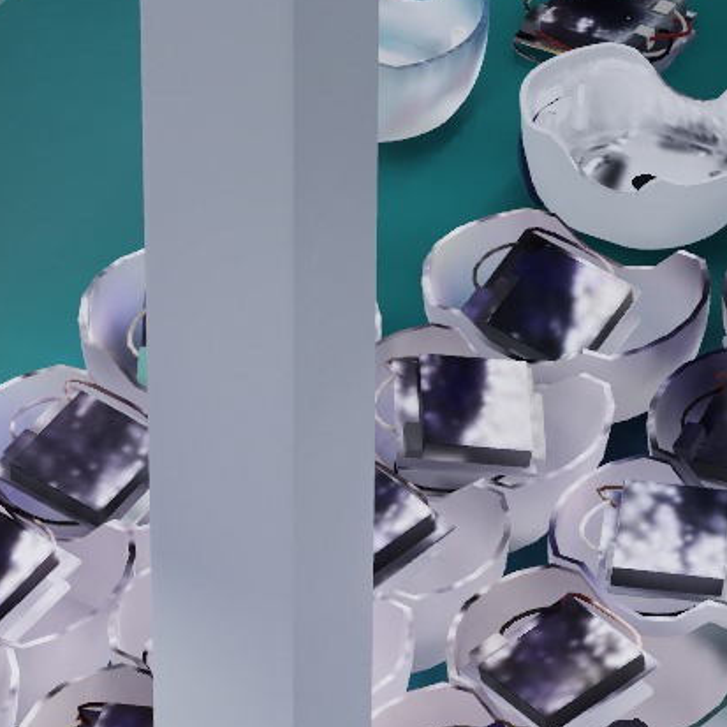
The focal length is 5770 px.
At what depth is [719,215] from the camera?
1991 millimetres

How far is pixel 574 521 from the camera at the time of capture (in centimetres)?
183.0

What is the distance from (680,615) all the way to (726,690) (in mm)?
28

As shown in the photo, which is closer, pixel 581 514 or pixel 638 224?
pixel 581 514

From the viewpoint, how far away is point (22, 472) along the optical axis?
1839 mm

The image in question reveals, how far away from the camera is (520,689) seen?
5.738 ft

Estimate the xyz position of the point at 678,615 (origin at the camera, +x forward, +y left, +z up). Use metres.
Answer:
(1.782, -0.097, -0.078)

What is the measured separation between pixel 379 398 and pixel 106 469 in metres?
0.106

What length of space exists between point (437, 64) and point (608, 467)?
9.63 inches

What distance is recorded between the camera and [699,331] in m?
1.904

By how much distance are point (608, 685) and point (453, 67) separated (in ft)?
1.167

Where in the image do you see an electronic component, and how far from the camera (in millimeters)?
[697,576], 1794 millimeters

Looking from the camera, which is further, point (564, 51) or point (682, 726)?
point (564, 51)

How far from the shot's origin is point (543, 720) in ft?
5.707

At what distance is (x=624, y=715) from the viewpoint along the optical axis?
1.790m

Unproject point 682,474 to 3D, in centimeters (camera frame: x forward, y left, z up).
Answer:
(184.2, -10.2, -3.5)

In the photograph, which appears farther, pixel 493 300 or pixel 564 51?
pixel 564 51

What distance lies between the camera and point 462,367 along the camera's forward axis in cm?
187.1
